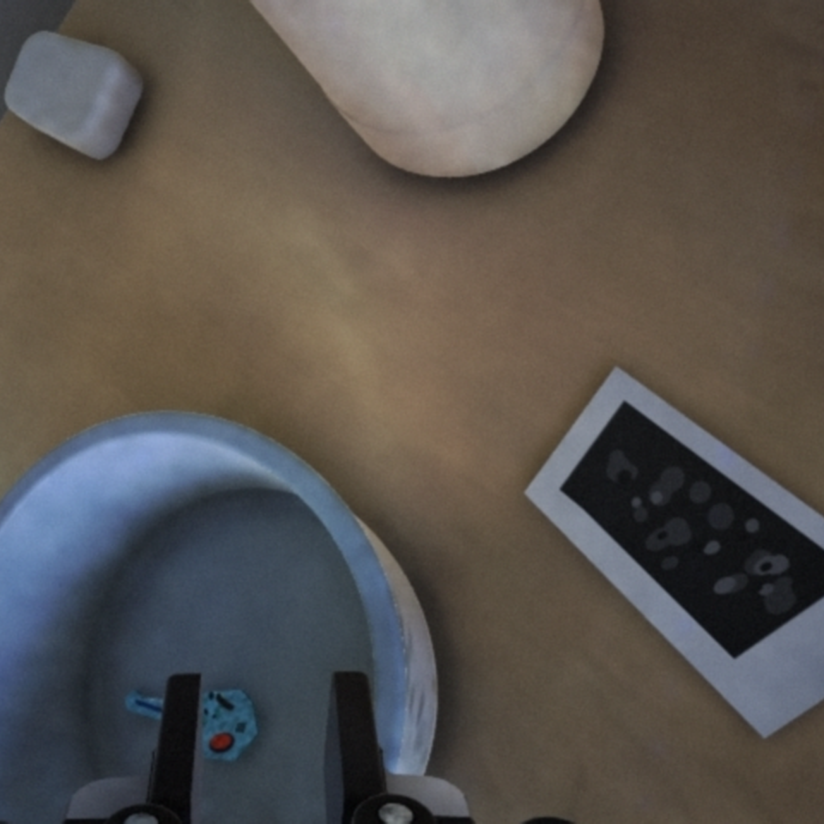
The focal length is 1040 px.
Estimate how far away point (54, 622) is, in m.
0.374
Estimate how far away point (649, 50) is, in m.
0.349
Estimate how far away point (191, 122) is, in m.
0.436
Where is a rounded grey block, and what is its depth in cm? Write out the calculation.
Location: (79, 107)
Endpoints: (52, 137), (93, 45)
Span in the image = √((93 - 52)² + (137 - 45)²) = 101 px
Actual span ≈ 4.2 cm
Distance from the camera = focal length × actual span / span in the image = 1040 × 4.2 / 101 = 43.2 cm
